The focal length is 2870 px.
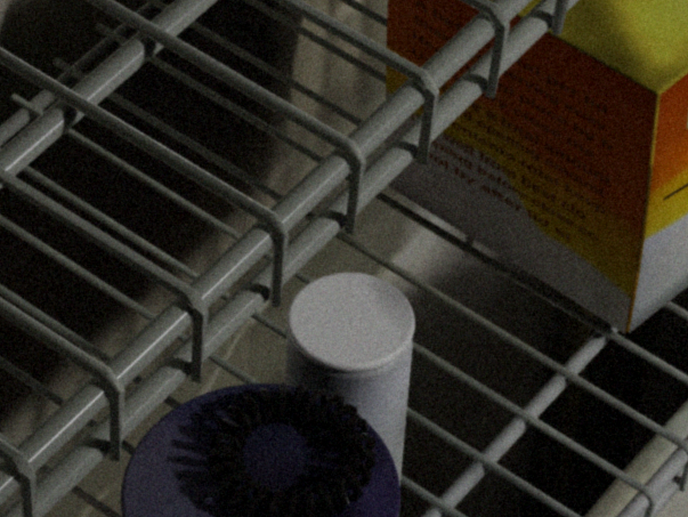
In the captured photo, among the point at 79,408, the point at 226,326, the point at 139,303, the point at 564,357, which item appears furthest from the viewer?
the point at 564,357

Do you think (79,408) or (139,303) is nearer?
(79,408)

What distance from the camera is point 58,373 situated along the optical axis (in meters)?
1.333

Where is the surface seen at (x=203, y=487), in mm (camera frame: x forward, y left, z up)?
(892, 44, -71)

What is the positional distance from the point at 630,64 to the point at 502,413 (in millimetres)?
1027

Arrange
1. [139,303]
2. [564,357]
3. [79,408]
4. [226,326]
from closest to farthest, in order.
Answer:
1. [79,408]
2. [226,326]
3. [139,303]
4. [564,357]

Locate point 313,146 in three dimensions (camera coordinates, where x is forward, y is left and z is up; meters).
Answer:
(1.457, 0.016, 0.057)

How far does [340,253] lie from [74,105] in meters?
0.976

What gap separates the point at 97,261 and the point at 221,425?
425mm

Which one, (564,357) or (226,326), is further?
(564,357)

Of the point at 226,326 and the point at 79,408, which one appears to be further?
the point at 226,326

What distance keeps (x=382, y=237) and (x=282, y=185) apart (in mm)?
165

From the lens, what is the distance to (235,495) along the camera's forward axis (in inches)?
34.57

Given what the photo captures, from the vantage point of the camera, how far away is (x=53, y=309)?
1297mm

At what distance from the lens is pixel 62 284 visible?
4.242 feet

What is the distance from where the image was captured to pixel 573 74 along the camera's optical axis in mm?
967

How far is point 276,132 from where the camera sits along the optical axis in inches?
43.62

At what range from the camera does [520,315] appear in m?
1.884

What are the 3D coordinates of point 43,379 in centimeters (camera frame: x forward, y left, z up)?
(132.3, 13.9, -5.6)

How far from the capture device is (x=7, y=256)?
4.063ft

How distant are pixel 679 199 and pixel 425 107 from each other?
0.410 m

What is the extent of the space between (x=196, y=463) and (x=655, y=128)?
0.193 metres

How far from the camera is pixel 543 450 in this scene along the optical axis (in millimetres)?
2035
